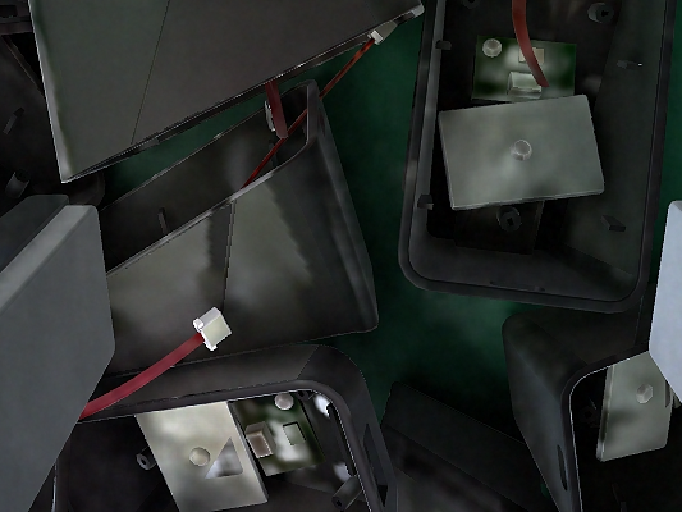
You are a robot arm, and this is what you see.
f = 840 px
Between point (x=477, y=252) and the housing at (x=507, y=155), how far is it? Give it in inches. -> I'd say 0.8 in.
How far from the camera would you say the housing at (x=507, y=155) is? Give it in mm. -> It's about 154 mm away.
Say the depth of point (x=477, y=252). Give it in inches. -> The depth is 6.5 in.
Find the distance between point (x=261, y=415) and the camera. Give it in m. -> I'd say 0.161 m.
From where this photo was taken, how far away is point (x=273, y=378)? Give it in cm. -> It's about 13.9 cm away.
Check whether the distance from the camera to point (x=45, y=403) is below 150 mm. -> Yep.
